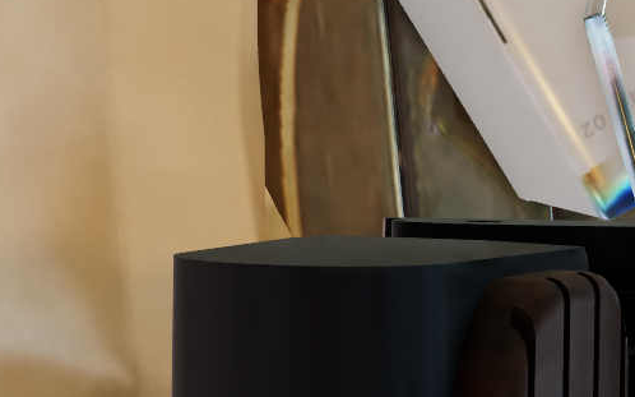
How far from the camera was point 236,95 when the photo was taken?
1.087 ft

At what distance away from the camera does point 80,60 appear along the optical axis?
32.5cm

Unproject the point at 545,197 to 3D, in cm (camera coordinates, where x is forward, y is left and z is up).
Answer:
(38.2, -7.0, 0.0)

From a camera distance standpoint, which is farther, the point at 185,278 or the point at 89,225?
the point at 89,225

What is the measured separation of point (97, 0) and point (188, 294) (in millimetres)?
290

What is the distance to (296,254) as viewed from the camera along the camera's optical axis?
0.05m

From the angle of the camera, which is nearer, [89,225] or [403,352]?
[403,352]

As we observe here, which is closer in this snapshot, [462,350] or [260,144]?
[462,350]

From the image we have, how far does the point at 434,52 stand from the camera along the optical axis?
37.4 cm

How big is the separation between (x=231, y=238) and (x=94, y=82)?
2.20 inches

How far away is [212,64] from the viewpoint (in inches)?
12.98

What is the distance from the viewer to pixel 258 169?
33.5cm

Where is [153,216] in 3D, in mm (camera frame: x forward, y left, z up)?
(335, 45, -5)

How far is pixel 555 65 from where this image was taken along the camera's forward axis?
1.142 ft

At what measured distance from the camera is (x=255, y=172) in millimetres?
335

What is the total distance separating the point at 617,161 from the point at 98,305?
15.4 cm

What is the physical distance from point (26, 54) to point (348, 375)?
0.29m
